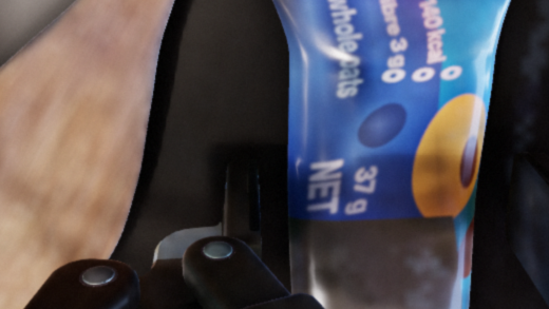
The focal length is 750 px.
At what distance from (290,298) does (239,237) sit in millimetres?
31

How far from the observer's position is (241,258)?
0.389 feet

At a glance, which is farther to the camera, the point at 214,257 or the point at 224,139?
the point at 224,139

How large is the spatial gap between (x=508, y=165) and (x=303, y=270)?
0.054 m

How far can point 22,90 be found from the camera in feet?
0.498

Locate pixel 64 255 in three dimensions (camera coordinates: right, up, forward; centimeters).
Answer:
(-4.8, -2.3, 17.1)

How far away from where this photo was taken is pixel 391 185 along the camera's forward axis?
0.156 metres

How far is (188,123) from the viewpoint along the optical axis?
6.59 inches

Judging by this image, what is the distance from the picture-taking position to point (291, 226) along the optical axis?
163 millimetres

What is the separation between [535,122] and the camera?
171 millimetres

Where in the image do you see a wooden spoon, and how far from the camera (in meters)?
(63, 133), 0.159 meters

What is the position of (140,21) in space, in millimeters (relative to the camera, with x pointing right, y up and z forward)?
(-26, 26, 146)

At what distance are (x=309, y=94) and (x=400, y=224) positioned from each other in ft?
0.115

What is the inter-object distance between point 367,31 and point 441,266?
0.186ft

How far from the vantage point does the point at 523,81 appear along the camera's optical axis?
0.548 feet

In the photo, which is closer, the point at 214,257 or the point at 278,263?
the point at 214,257

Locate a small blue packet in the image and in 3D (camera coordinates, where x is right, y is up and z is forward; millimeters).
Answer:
(393, 269), at (26, -25, 164)

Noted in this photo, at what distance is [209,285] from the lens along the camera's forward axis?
11.2 cm
